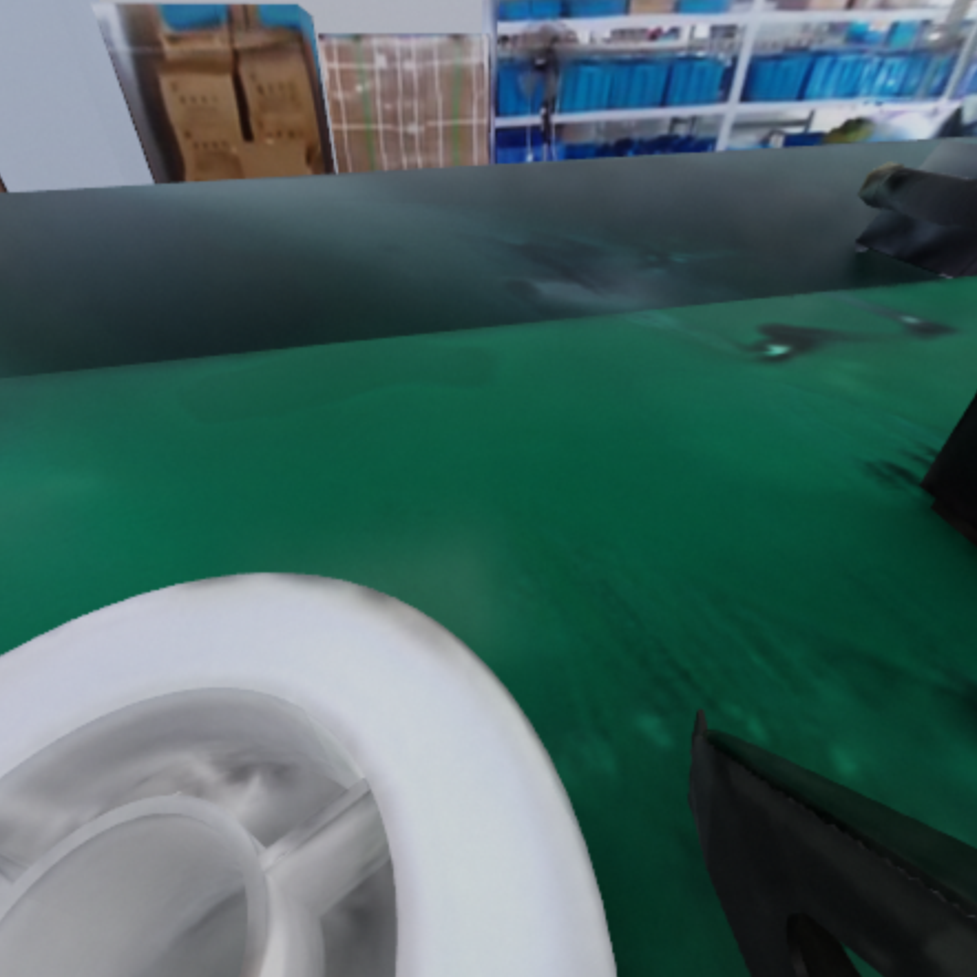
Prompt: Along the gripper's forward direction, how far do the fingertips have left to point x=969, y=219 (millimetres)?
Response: around 252 mm

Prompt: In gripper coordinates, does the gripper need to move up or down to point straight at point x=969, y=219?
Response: up

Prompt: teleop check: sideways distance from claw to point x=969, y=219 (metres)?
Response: right 0.325 m

